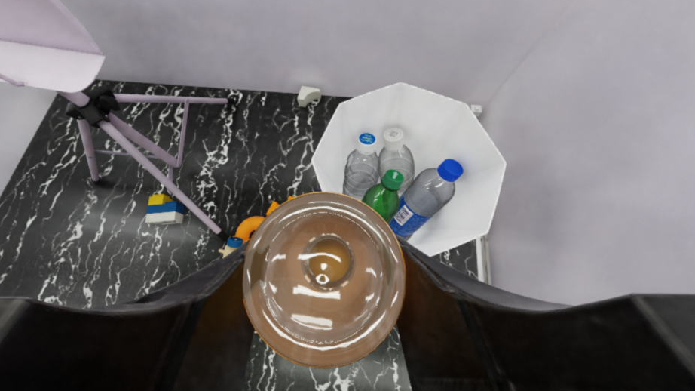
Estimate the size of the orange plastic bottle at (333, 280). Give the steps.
Physical size ~ 6.0 cm
Opposite edges: (242, 280), (406, 280)
Size in pixels = 406 - 242 = 164 px
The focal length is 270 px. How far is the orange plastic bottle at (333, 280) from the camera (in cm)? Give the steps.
Distance from the camera = focal length * physical size / size in pixels = 270 * 6.0 / 164 = 9.9 cm
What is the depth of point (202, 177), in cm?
64.9
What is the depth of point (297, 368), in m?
0.500
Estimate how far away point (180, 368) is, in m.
0.062
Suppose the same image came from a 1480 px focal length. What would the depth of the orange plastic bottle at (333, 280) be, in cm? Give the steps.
Distance from the camera = focal length * physical size / size in pixels = 1480 * 6.0 / 164 = 54.1 cm
